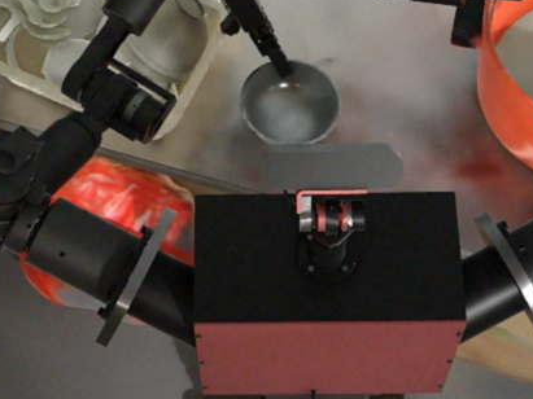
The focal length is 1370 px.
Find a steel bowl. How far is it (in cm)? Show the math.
Position in the image: (288, 114)
Endpoints: (240, 103), (340, 99)
Apparent size = √((340 − 240)² + (103 − 99)²) = 100 px
Physical size ≈ 16.8 cm
Distance = focal length × physical size ÷ apparent size = 1370 × 16.8 ÷ 100 = 230.2 cm
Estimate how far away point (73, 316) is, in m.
3.035
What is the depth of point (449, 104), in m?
2.365
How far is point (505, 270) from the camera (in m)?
1.659
